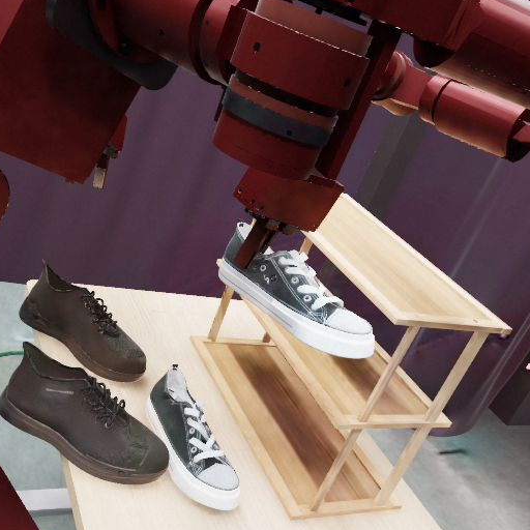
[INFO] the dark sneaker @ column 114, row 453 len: 27 centimetres
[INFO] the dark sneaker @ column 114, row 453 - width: 11 centimetres
